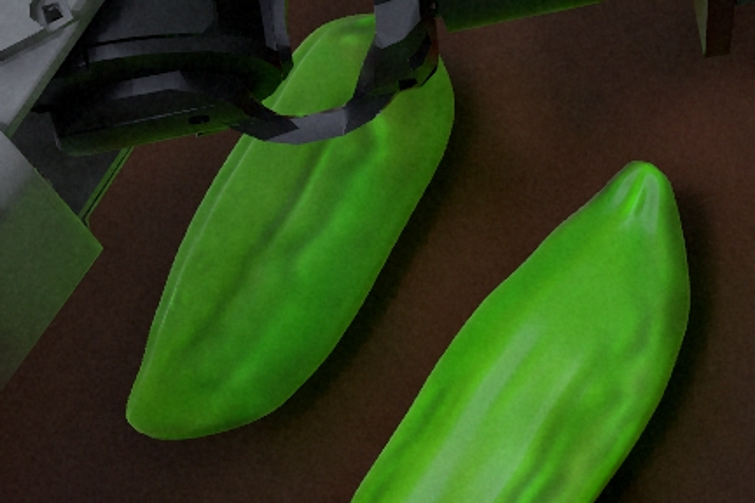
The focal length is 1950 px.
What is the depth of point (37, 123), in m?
0.409
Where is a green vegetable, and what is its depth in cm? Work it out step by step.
Position in the image: (263, 259)
Opposite edges: (204, 197), (370, 288)
Size in the image = √((370 − 204)² + (288 − 197)²) = 189 px
True size ≈ 4.9 cm
Distance from the camera = focal length × true size ÷ size in the image = 1950 × 4.9 ÷ 189 = 50.6 cm
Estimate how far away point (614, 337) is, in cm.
43.6
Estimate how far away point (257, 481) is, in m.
0.520
